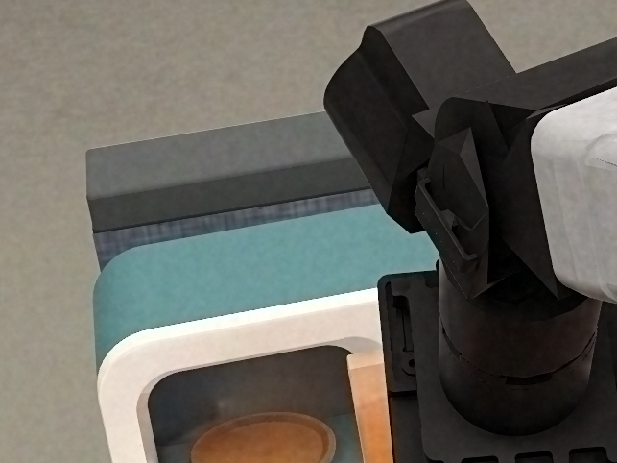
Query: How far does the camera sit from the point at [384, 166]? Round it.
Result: Approximately 71 centimetres.
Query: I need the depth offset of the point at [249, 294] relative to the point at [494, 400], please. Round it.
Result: Approximately 30 centimetres.
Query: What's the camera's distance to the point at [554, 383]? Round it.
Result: Approximately 72 centimetres.
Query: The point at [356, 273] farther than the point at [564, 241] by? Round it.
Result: Approximately 44 centimetres.
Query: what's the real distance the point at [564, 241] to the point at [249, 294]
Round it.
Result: Approximately 45 centimetres.
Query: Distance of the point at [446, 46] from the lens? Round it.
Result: Approximately 70 centimetres.
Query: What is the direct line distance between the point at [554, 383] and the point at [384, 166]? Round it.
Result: Approximately 10 centimetres.
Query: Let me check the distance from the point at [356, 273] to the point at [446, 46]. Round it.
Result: Approximately 35 centimetres.
